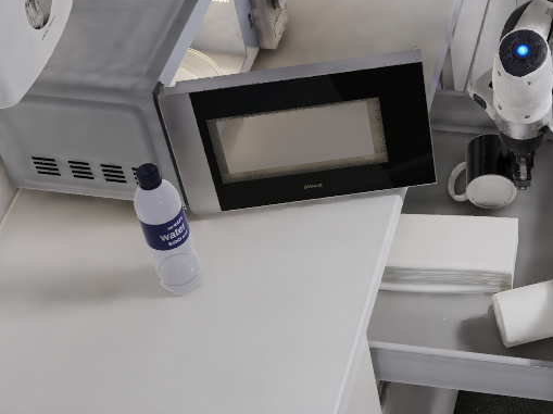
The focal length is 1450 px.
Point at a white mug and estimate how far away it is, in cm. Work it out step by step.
Position in the image: (526, 311)
Endpoints: (524, 287), (537, 340)
Span in the image = √((537 - 524)² + (340 - 287)²) = 55 px
Physical span ≈ 8.0 cm
Distance from the camera = focal length × physical span / span in the image = 1450 × 8.0 / 55 = 210.9 cm
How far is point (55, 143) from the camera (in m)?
2.065
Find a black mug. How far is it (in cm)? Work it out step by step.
Position in the image: (492, 176)
Endpoints: (481, 135), (481, 207)
Span in the image = 207 - 135 = 72 px
Physical span ≈ 11.8 cm
Distance from the camera = focal length × physical span / span in the image = 1450 × 11.8 / 72 = 237.6 cm
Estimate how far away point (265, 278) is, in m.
2.028
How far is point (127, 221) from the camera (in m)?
2.129
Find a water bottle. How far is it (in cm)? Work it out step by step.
Position in the image: (161, 205)
Endpoints: (147, 244), (189, 230)
Span in the image = √((189 - 147)² + (244 - 230)²) = 44 px
Physical span ≈ 5.9 cm
Distance from the camera = focal length × physical span / span in the image = 1450 × 5.9 / 44 = 194.4 cm
